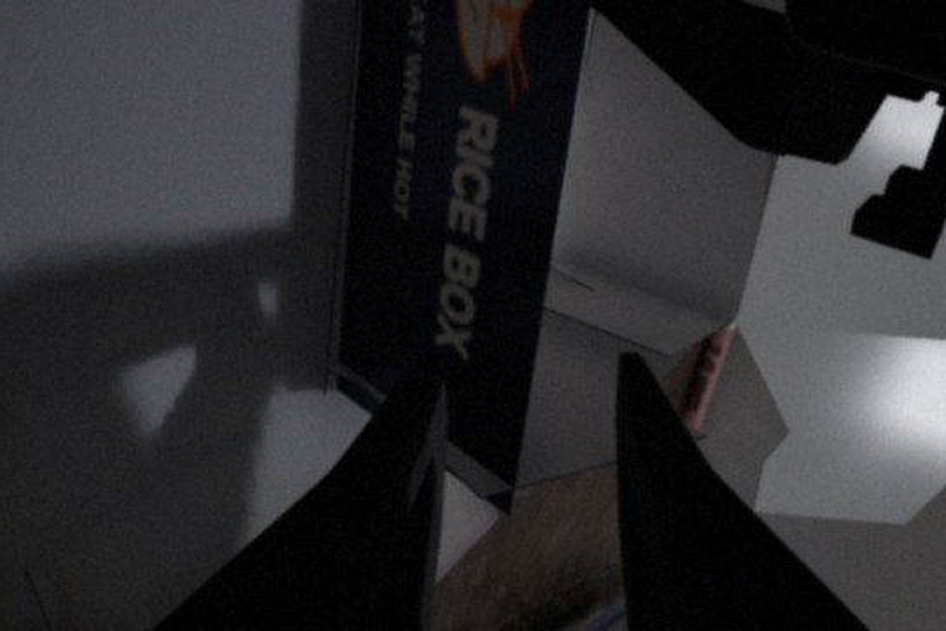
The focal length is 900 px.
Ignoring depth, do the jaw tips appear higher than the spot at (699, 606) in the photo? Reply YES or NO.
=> YES
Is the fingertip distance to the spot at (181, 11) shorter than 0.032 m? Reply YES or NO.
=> NO
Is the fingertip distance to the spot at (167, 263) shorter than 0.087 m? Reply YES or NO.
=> YES
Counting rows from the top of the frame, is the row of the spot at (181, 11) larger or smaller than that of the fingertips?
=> smaller
